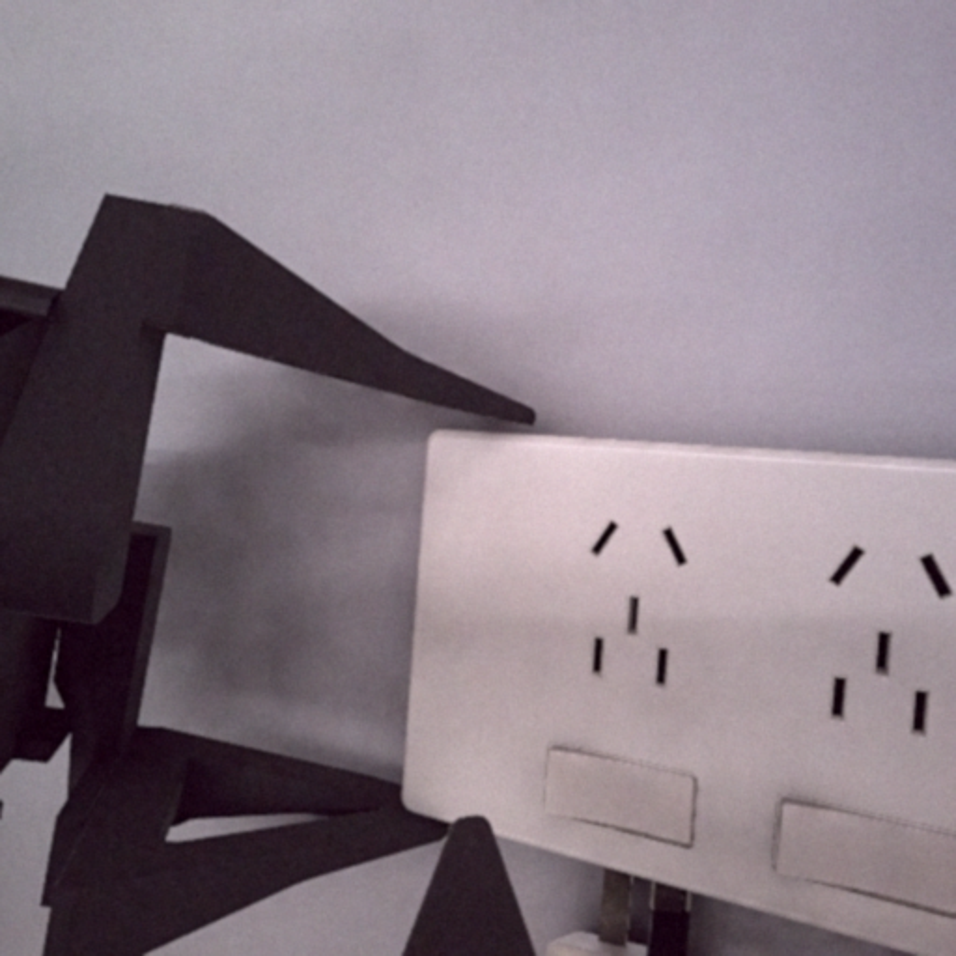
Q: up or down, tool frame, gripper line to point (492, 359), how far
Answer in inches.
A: Aligning the fingers with point (492, 359), as seen in the wrist camera, takes a vertical move of 1.4 inches up.
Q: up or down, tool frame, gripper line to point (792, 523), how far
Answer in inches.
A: Aligning the fingers with point (792, 523), as seen in the wrist camera, takes a vertical move of 1.0 inches up.
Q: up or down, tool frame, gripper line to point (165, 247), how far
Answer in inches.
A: Aligning the fingers with point (165, 247), as seen in the wrist camera, takes a vertical move of 2.9 inches up.
